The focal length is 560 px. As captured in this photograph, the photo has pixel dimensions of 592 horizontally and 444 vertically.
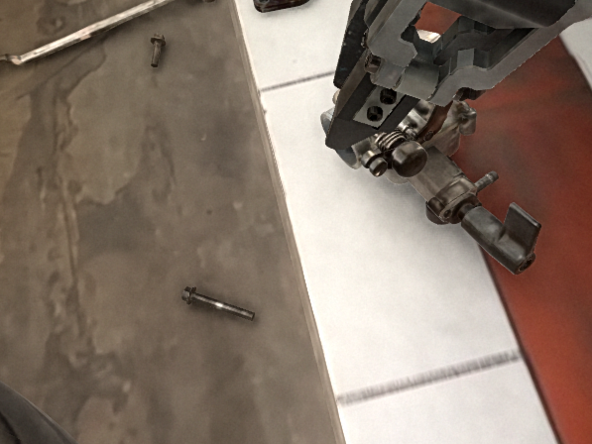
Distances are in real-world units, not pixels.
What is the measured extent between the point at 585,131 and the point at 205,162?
0.25 meters

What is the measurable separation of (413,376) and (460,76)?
0.631 ft

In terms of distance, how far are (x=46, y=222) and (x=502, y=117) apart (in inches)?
12.47

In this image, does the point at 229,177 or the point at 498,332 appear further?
the point at 229,177

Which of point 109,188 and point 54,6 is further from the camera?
point 54,6

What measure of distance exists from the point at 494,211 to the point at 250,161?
0.559ft

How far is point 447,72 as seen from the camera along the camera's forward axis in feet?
0.48

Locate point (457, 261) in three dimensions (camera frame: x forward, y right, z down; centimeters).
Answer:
(31.6, 9.2, 2.2)

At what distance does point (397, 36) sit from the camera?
134 millimetres

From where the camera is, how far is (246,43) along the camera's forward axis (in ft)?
1.29

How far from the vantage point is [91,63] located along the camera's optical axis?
0.45m

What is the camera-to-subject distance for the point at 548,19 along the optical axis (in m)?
0.11

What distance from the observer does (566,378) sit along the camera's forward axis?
286 mm

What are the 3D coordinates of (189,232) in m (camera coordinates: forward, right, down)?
(0.382, -0.072, 0.007)

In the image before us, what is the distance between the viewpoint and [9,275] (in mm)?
383

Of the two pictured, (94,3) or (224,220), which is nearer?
(224,220)

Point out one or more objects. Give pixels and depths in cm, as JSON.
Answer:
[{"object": "long flange bolt", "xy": [188, 296], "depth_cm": 35.1}, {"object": "silver ring wrench", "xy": [94, 27], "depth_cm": 45.0}]

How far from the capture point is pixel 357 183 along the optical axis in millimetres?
342
